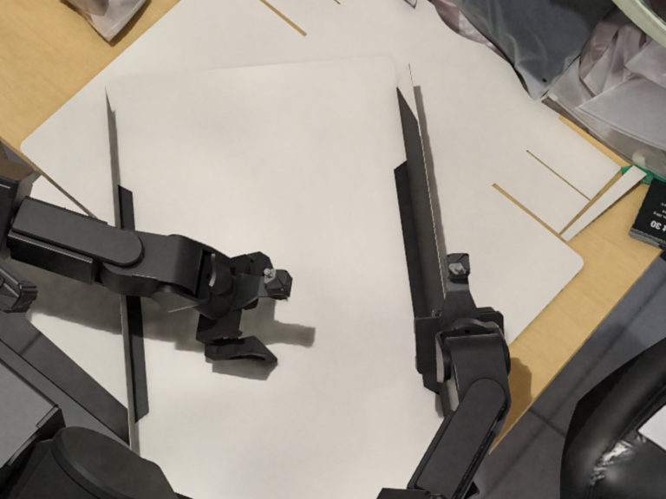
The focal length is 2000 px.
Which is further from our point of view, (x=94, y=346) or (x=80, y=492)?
(x=94, y=346)

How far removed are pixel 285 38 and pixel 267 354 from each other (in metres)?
0.46

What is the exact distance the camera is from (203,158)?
2.50 meters

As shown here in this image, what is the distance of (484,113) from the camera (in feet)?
8.36

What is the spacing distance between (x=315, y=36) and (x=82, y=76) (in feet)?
1.00

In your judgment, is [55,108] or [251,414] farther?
[55,108]

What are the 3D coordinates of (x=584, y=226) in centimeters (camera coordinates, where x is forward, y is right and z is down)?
(248.1, 31.2, -2.9)

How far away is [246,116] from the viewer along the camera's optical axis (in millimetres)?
2533

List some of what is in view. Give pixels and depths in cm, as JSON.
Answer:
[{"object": "white flat strip", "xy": [638, 174], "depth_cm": 250.5}]

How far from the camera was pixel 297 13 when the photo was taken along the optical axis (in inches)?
102.44

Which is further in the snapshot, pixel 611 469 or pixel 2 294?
pixel 611 469

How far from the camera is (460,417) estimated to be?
6.932ft

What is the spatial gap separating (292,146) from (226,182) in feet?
0.32

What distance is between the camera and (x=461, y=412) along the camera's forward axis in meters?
2.12

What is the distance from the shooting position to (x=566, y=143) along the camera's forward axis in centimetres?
253.3

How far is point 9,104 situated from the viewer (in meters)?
2.53

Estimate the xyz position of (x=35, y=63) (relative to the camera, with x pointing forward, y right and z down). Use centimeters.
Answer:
(256.1, -38.2, -23.8)

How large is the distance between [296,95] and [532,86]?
30.0 centimetres
